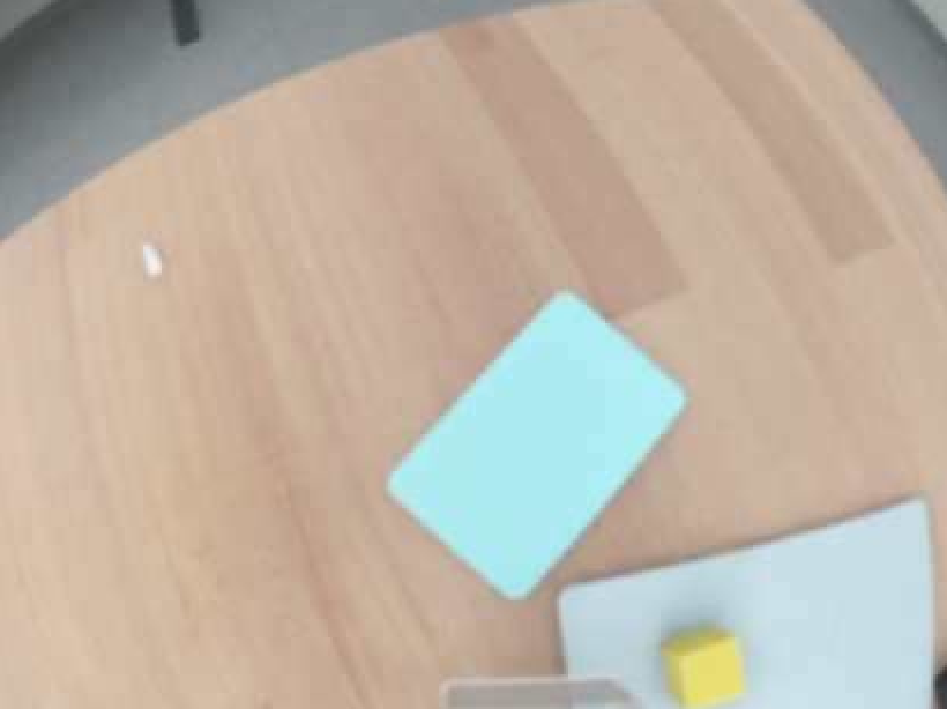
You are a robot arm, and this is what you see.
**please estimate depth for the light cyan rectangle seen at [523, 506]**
20.8 centimeters

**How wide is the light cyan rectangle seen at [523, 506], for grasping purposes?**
6.9 centimeters

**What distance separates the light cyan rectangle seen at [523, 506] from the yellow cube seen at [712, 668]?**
9.5 centimeters

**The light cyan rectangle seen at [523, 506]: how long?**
11.0 centimeters

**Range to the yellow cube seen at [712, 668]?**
17.3 centimeters

